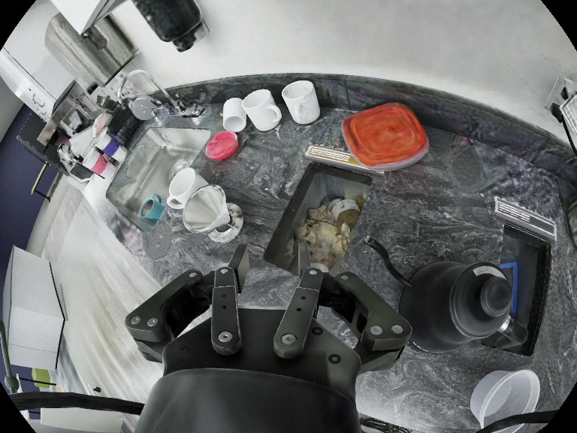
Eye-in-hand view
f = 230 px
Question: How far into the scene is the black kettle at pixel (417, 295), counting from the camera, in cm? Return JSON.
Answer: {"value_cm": 26.4}

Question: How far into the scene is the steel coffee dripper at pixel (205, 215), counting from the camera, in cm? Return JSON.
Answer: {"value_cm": 47.9}

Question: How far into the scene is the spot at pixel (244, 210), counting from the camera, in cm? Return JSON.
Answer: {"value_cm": 50.3}

